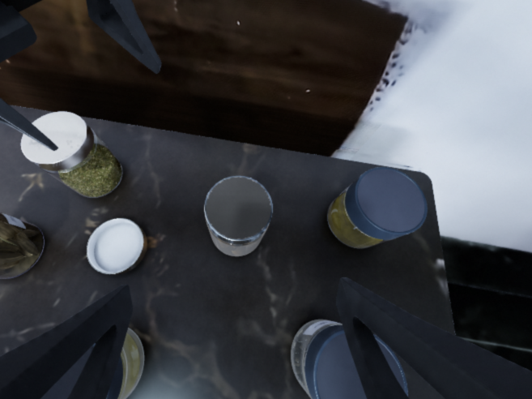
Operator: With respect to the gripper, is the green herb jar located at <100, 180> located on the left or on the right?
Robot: Left.
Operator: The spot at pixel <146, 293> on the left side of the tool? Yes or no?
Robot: Yes.
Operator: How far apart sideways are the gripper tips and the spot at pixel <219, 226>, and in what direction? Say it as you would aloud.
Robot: Sixteen millimetres to the left.
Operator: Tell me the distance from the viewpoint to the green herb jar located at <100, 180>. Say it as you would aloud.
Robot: Three hundred sixty-seven millimetres.
